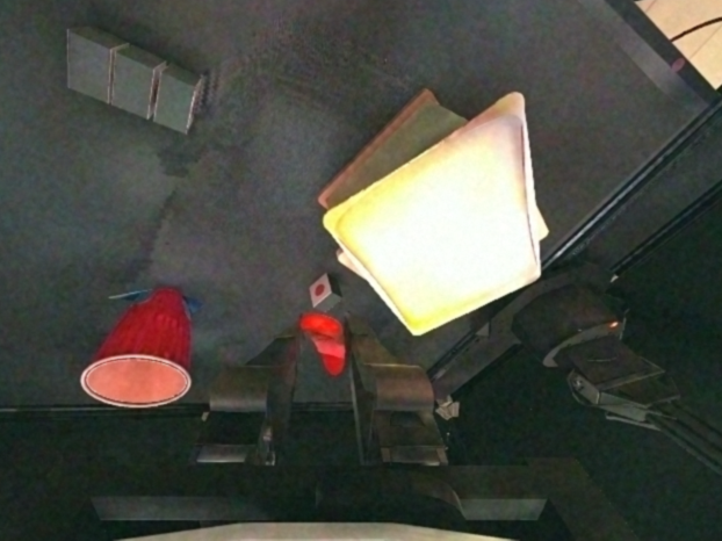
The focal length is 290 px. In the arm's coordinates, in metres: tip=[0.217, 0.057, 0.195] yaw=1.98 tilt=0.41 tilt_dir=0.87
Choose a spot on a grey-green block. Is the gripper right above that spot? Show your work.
Grey-green block: at (96, 78)
Going straight down, the gripper lands at: (293, 185)
Gap right in the image: about -0.125 m
Gap up in the image: about 0.108 m
Image right, in the arm's axes = (cos(yaw), sin(yaw)) = (cos(1.98), sin(1.98)) = (-0.398, 0.917)
Image up, in the arm's axes = (-sin(yaw), cos(yaw)) = (-0.917, -0.398)
Move = gap right * image right + gap up * image up = -0.125 * (-0.398, 0.917) + 0.108 * (-0.917, -0.398) = (-0.049, -0.158) m
Goal = tip + move = (0.217, 0.057) + (-0.049, -0.158) = (0.168, -0.101) m
Length of the move = sqrt((-0.049)^2 + (-0.158)^2) = 0.165 m
Lined up (within 0.02 m)? 0.165 >= 0.02, so no
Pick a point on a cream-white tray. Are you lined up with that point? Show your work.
Cream-white tray: at (439, 257)
Going straight down, the gripper lands at: (293, 185)
Gap right in the image: about 0.118 m
Gap up in the image: about -0.026 m
Image right, in the arm's axes = (cos(yaw), sin(yaw)) = (cos(1.98), sin(1.98)) = (-0.398, 0.917)
Image up, in the arm's axes = (-sin(yaw), cos(yaw)) = (-0.917, -0.398)
Move = gap right * image right + gap up * image up = 0.118 * (-0.398, 0.917) + (-0.026) * (-0.917, -0.398) = (-0.023, 0.119) m
Goal = tip + move = (0.217, 0.057) + (-0.023, 0.119) = (0.194, 0.176) m
Length of the move = sqrt((-0.023)^2 + 0.119^2) = 0.121 m
Lined up (within 0.02 m)? 0.121 >= 0.02, so no
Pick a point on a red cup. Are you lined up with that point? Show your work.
Red cup: at (142, 351)
Going straight down, the gripper lands at: (293, 185)
Gap right in the image: about -0.167 m
Gap up in the image: about -0.109 m
Image right, in the arm's axes = (cos(yaw), sin(yaw)) = (cos(1.98), sin(1.98)) = (-0.398, 0.917)
Image up, in the arm's axes = (-sin(yaw), cos(yaw)) = (-0.917, -0.398)
Move = gap right * image right + gap up * image up = -0.167 * (-0.398, 0.917) + (-0.109) * (-0.917, -0.398) = (0.166, -0.110) m
Goal = tip + move = (0.217, 0.057) + (0.166, -0.110) = (0.383, -0.053) m
Length of the move = sqrt(0.166^2 + (-0.110)^2) = 0.199 m
Lined up (within 0.02 m)? 0.199 >= 0.02, so no
